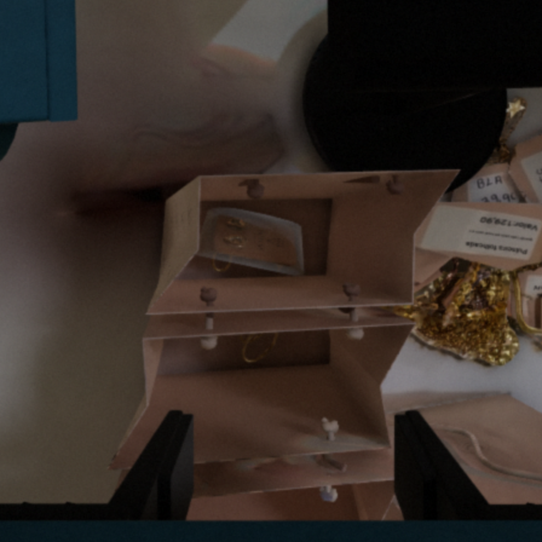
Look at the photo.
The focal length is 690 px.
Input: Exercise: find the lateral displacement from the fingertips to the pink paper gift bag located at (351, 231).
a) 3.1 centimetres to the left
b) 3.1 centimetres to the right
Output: b) 3.1 centimetres to the right
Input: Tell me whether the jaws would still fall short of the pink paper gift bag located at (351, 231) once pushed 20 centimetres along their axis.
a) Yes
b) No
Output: b) No
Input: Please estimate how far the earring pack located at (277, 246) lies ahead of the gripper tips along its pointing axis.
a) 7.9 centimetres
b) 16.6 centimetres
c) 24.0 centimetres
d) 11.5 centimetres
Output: b) 16.6 centimetres
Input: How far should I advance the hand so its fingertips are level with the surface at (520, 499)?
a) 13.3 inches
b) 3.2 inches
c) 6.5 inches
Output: b) 3.2 inches
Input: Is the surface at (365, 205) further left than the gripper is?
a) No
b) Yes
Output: a) No
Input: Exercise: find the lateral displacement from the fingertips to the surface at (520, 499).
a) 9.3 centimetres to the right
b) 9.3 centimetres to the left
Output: a) 9.3 centimetres to the right
